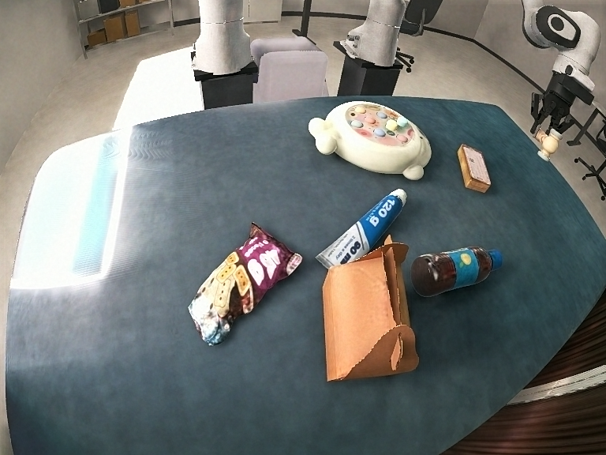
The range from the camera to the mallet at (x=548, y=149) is 17.4 in.
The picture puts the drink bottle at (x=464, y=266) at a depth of 13.3 in.
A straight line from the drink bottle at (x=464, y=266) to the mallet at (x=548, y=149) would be 15.7 in long.
